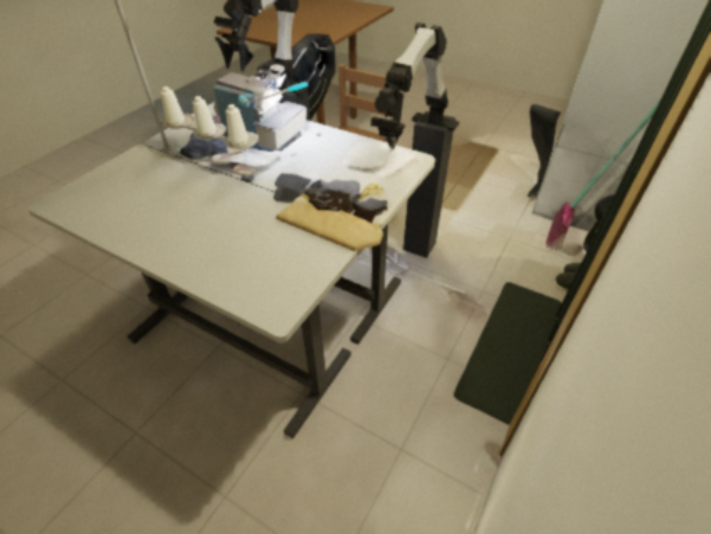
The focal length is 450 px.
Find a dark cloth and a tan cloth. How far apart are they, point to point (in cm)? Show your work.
Dark cloth: pixel (329, 196), depth ≈ 153.5 cm
Tan cloth: pixel (342, 227), depth ≈ 141.6 cm
Gap in the image plane ≈ 12.5 cm
Depth gap = 153.5 - 141.6 = 11.9 cm
Total distance = √(gap in the image plane² + depth gap²) = √(12.5² + 11.9²) = 17.3 cm
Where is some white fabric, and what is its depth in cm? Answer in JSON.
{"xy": [377, 156], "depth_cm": 167.8}
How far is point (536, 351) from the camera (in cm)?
197.6
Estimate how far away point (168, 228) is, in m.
1.45
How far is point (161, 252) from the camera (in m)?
1.37
